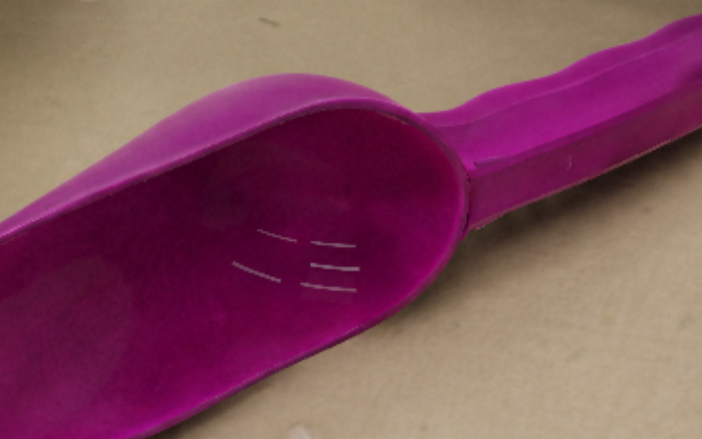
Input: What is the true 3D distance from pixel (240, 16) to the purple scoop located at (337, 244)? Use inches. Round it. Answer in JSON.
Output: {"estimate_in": 4}
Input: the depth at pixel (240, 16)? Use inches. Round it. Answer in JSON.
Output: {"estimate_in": 15}
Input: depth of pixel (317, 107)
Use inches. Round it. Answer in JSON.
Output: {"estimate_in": 10}
